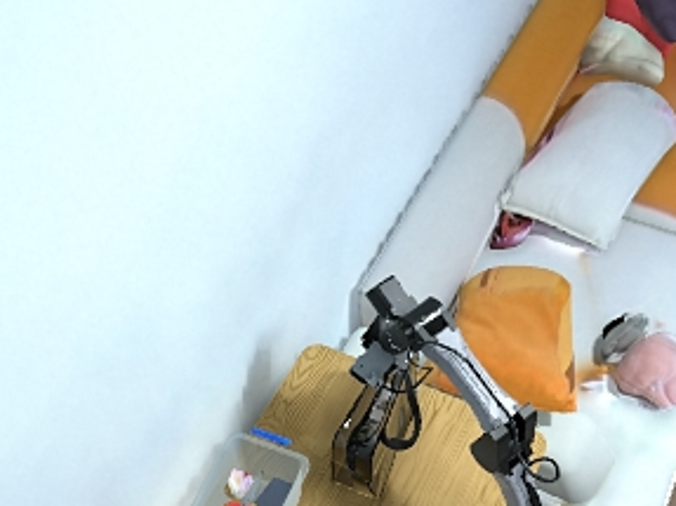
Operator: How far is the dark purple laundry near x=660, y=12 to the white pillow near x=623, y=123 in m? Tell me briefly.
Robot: Straight line: 0.43 metres.
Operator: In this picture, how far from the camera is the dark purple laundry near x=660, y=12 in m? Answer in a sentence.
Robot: It's roughly 3.01 metres from the lens.
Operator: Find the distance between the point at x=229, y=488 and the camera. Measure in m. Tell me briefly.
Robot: Around 1.81 metres.
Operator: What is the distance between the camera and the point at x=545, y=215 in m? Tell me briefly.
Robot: Somewhere near 2.63 metres.
